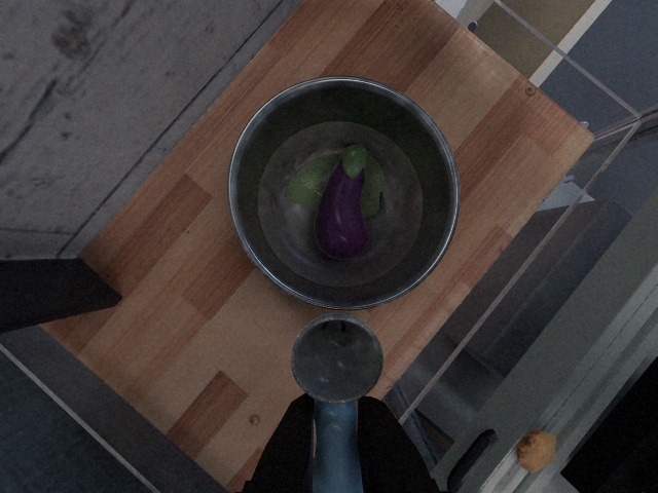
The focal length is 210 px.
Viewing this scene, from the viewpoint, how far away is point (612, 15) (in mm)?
704

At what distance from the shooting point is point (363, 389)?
0.280ft

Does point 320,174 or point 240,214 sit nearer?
point 240,214

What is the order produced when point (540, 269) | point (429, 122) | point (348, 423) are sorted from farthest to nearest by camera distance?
1. point (540, 269)
2. point (429, 122)
3. point (348, 423)

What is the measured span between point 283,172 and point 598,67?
1211 millimetres

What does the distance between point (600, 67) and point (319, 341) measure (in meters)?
1.266

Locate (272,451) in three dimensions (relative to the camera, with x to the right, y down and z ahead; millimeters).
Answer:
(-18, 65, 67)

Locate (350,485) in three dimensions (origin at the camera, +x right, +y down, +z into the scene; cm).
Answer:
(0.8, 9.2, 8.1)

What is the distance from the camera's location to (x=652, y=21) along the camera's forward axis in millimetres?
704

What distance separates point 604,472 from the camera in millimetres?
152

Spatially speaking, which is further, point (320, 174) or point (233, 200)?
point (320, 174)

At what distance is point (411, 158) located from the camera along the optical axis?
0.131 meters

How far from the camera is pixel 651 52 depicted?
2.302ft

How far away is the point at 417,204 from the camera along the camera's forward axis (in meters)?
0.138

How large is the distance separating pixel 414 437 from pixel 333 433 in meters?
0.287

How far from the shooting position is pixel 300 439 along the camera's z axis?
2.80 inches

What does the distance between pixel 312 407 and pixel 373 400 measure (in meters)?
0.028
